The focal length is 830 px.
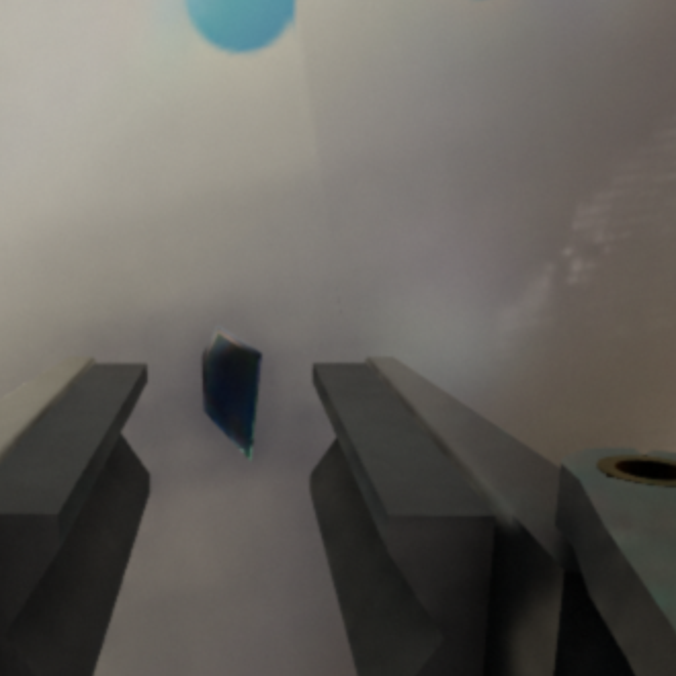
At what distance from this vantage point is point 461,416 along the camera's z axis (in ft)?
0.281

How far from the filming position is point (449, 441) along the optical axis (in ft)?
0.250

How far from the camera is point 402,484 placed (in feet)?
0.217

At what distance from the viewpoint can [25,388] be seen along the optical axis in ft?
0.307

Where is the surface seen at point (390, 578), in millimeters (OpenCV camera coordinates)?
(5, 22, 75)

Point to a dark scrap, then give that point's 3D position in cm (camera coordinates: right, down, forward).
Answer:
[220,404], at (-1.9, 1.1, 13.2)

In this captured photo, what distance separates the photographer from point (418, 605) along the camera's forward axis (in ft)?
0.222

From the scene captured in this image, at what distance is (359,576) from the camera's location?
8.2 cm

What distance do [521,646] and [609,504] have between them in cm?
1.5

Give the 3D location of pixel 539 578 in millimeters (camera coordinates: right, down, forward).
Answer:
(12, 15, 51)

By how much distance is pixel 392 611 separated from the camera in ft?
0.233

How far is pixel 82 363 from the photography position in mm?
110
